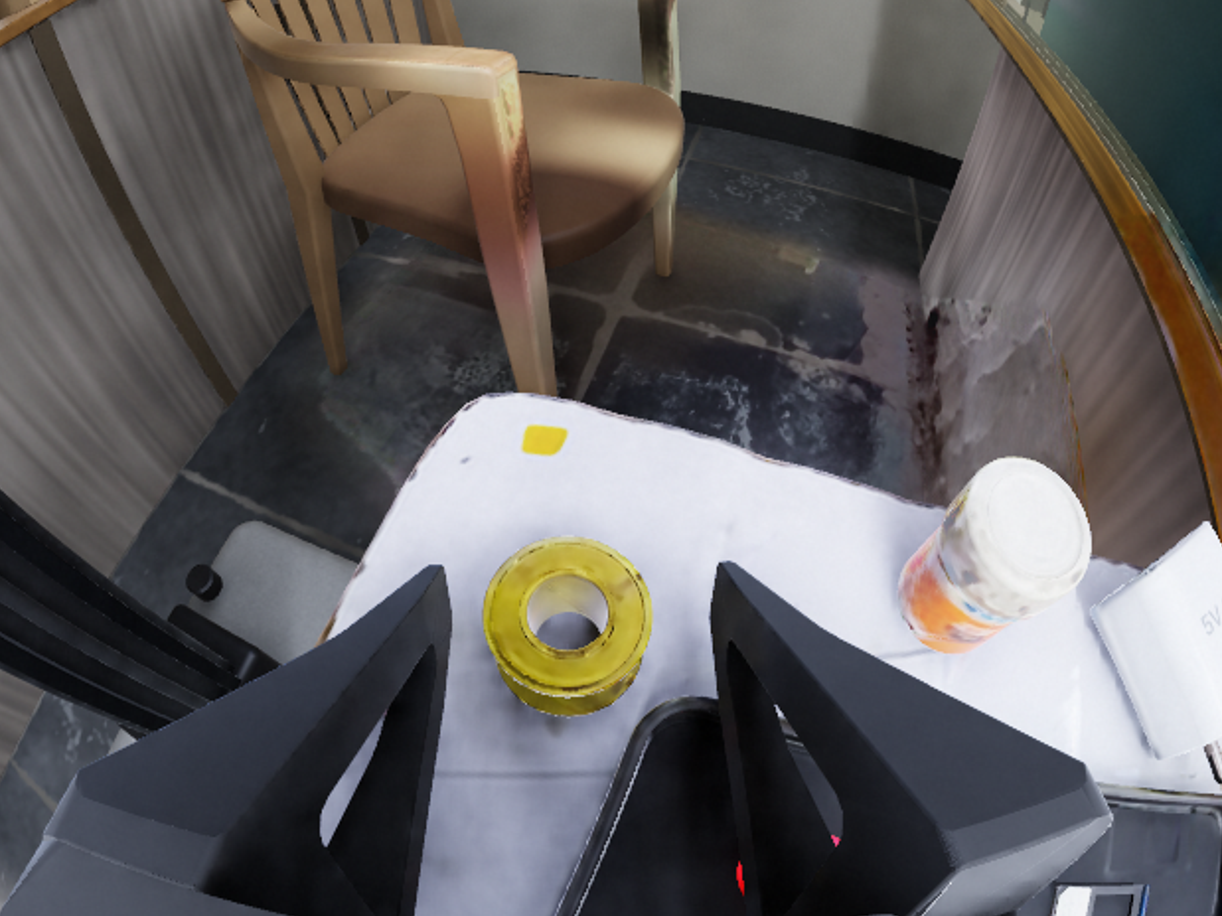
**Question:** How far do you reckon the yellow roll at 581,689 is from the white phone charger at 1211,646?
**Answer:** roughly 14.5 centimetres

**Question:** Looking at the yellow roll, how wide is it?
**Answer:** roughly 3.1 centimetres

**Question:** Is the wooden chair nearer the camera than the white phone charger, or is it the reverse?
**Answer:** the white phone charger

